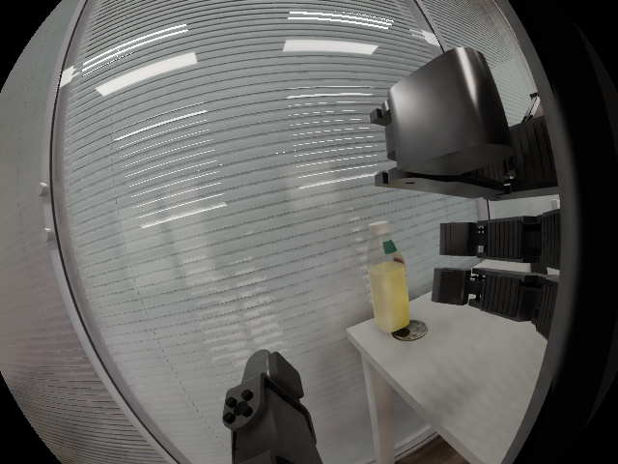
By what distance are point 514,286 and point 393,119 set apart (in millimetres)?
107

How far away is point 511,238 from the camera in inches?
3.63

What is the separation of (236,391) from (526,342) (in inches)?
15.60

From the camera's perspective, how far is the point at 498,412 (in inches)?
5.53

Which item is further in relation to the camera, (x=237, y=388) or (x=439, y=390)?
(x=439, y=390)

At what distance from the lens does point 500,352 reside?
8.90 inches

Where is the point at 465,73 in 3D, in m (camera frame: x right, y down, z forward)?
(0.030, -0.030, 0.030)

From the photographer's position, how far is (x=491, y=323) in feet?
0.971

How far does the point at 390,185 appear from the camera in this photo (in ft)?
0.213

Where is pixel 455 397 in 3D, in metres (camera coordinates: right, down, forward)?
(0.178, 0.202, 0.194)

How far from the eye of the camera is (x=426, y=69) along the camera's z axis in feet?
0.126

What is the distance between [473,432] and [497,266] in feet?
1.642

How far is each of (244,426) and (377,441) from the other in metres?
0.673

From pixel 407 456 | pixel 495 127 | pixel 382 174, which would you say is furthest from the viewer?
pixel 407 456

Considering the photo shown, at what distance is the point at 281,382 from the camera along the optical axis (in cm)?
7.7

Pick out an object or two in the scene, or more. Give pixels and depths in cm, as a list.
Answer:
- yellow drink bottle [389, 308]: 37.3 cm

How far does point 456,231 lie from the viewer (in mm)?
135

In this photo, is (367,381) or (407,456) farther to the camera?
(407,456)
